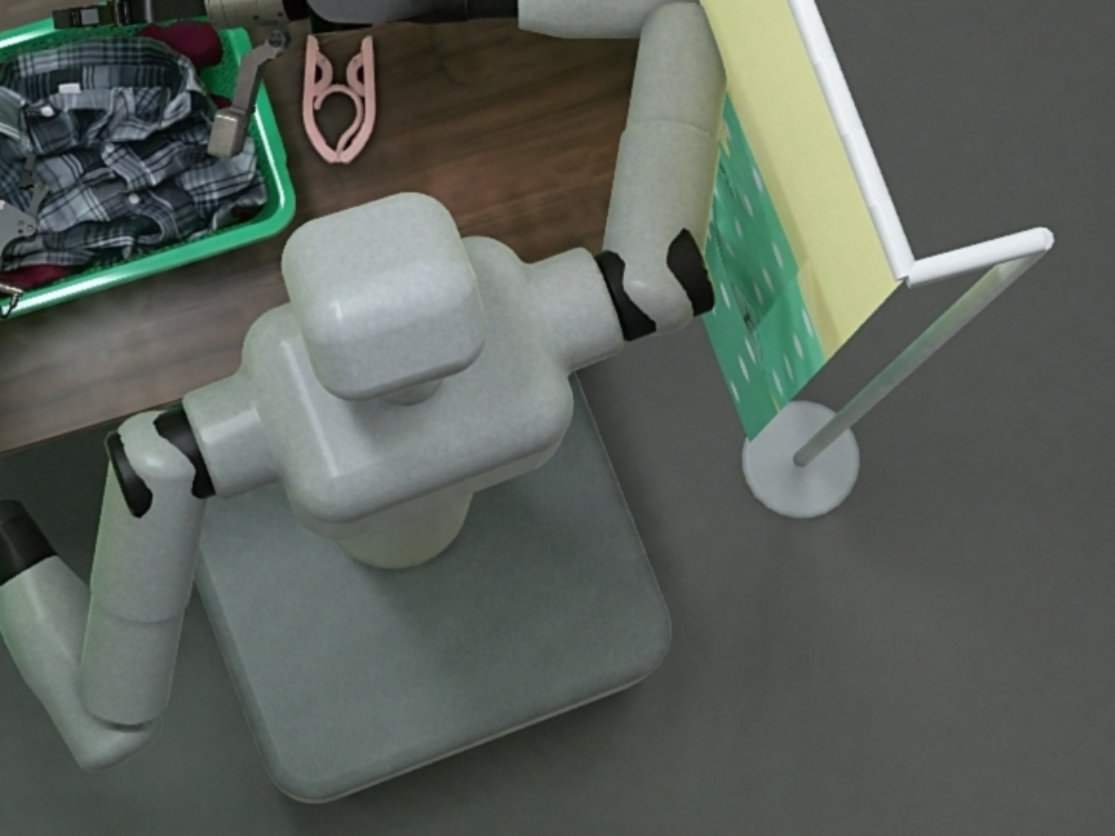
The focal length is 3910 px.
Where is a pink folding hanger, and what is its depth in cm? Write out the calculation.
Pixel: (354, 91)
Edges: (303, 99), (375, 99)
Size in pixels = 375 − 303 = 72 px
Real size ≈ 7.2 cm
Depth = focal length × real size ÷ size in pixels = 3910 × 7.2 ÷ 72 = 391.0 cm
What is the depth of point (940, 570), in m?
4.621
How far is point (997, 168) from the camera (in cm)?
469.7
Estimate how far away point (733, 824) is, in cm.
456.8
